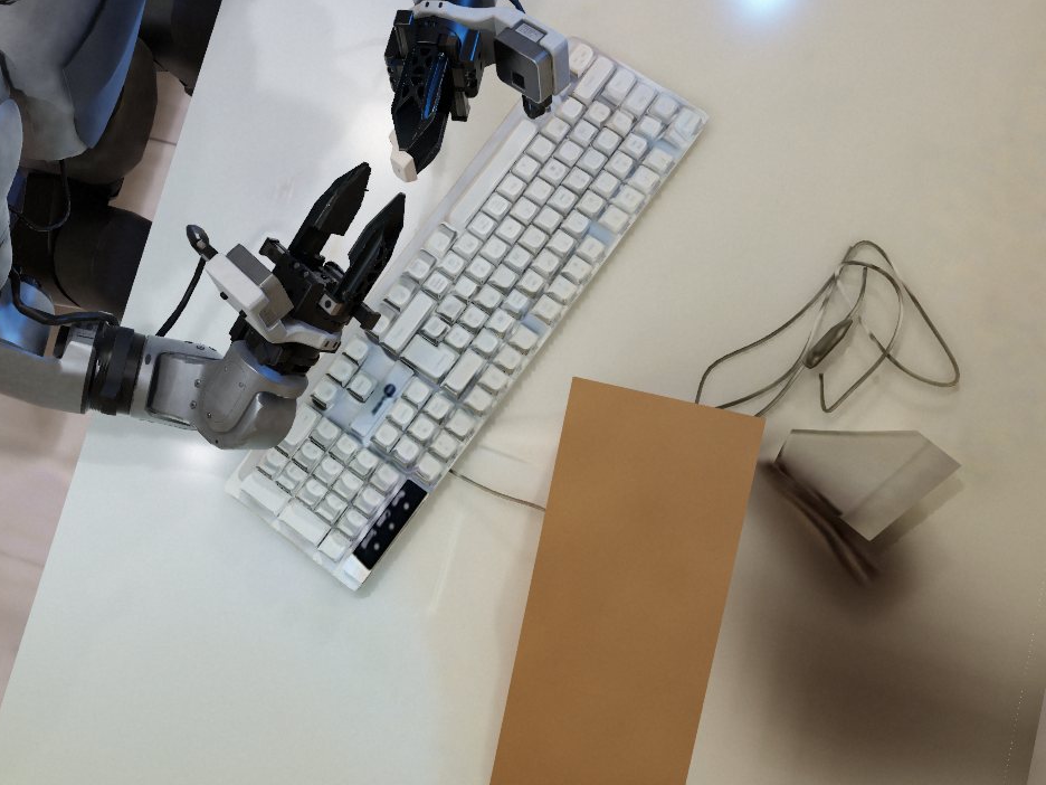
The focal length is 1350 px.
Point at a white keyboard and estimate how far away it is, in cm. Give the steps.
Location: (443, 372)
Endpoints: (288, 542), (640, 72)
Span in the image = sqrt((640 - 288)^2 + (542 - 72)^2) = 587 px
Physical span ≈ 44.5 cm
Depth = focal length * physical span / span in the image = 1350 * 44.5 / 587 = 102.3 cm
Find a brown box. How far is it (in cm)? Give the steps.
Location: (626, 677)
Endpoints: (531, 580), (721, 619)
Span in the image = sqrt((721 - 531)^2 + (619 - 580)^2) = 194 px
Physical span ≈ 11.9 cm
Depth = focal length * physical span / span in the image = 1350 * 11.9 / 194 = 82.8 cm
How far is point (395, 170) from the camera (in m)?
0.883
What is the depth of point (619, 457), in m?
0.856
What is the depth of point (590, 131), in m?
1.029
